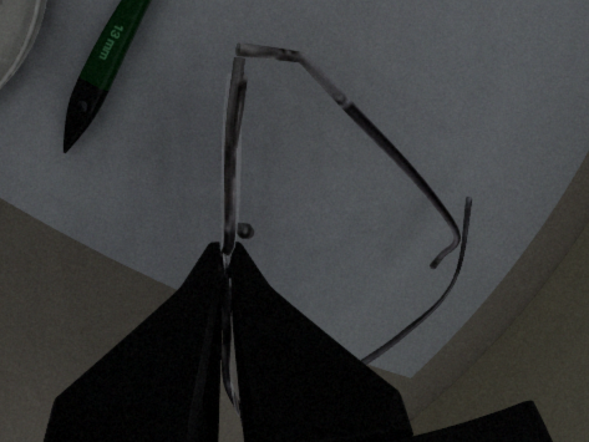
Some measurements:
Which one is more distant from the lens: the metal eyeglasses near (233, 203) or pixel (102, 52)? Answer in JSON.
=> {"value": "pixel (102, 52)"}
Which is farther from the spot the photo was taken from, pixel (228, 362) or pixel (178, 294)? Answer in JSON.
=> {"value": "pixel (228, 362)"}
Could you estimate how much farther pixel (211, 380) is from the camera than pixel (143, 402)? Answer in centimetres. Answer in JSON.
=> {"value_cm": 4.9}
